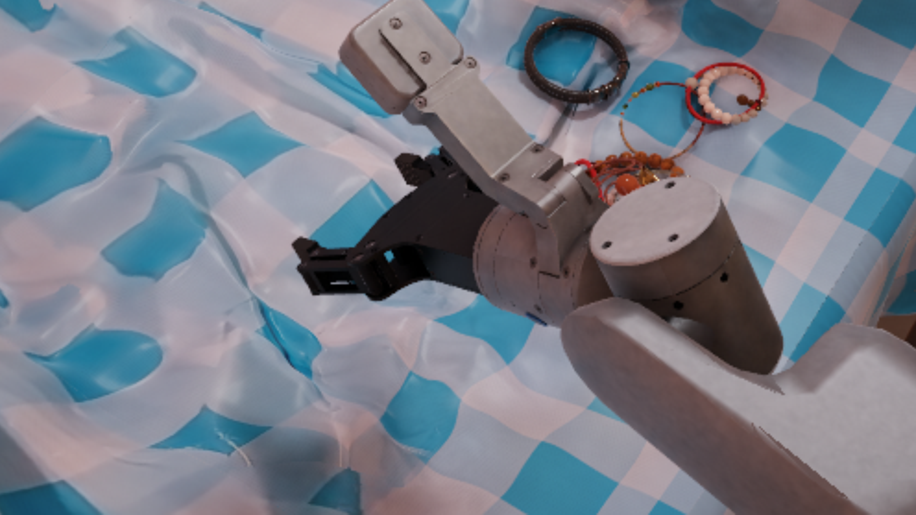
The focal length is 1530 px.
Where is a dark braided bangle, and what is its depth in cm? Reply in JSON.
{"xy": [562, 96], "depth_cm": 108.3}
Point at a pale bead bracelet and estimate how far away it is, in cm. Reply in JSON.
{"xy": [711, 76], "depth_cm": 108.9}
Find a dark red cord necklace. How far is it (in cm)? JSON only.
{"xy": [623, 189], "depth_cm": 102.8}
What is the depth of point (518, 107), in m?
1.084
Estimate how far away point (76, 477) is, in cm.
81.3
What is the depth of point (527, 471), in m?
0.888
